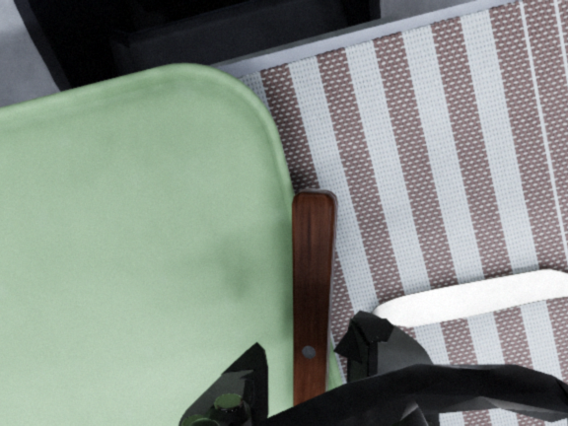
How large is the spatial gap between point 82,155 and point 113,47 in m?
0.409

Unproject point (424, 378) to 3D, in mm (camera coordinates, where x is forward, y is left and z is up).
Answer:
(63, -17, -20)

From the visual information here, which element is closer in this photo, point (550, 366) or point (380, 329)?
point (380, 329)

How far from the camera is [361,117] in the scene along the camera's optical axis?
208mm

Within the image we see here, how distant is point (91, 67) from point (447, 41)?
413mm

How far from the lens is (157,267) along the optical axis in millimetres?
219

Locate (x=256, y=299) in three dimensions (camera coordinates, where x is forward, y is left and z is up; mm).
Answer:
(219, 11, -36)

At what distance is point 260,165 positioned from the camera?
208mm

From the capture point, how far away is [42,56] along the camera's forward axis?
0.471 meters

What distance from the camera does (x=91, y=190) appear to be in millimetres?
214

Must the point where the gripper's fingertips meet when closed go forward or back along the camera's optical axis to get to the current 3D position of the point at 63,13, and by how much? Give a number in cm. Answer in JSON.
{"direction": "forward", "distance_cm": 29.2}

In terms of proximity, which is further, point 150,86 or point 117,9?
point 117,9

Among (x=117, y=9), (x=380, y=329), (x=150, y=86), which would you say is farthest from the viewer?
(x=117, y=9)

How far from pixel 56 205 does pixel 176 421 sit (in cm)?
10.4

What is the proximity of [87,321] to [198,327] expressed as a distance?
1.83 inches

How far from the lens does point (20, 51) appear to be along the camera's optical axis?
468 millimetres

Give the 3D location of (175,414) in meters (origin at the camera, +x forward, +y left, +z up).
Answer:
(0.231, 0.047, -0.087)

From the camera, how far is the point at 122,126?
8.22 inches

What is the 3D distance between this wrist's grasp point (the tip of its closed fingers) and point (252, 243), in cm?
5.2

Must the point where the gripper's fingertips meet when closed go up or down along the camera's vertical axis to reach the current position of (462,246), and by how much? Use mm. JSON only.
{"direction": "up", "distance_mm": 45}

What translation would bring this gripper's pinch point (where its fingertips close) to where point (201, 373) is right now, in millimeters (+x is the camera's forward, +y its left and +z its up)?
(24, 42, -9)

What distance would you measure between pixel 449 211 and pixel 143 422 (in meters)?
0.158

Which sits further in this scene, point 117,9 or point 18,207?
point 117,9

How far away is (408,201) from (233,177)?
0.233 ft

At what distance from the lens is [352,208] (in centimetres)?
21.4

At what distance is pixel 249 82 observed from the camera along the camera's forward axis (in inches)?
8.16

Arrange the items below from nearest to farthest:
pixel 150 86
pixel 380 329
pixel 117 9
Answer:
pixel 380 329, pixel 150 86, pixel 117 9
